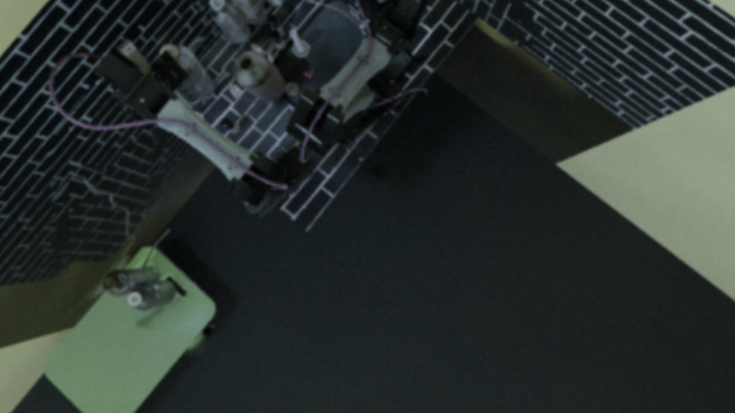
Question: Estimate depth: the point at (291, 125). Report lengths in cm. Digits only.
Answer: 115

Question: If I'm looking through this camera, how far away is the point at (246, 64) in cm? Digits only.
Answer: 141

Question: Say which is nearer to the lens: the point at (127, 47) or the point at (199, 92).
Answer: point at (127, 47)

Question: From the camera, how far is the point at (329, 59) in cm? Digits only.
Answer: 154

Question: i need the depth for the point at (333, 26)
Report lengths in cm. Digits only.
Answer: 154

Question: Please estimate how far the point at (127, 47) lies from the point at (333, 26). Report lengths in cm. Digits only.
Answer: 59

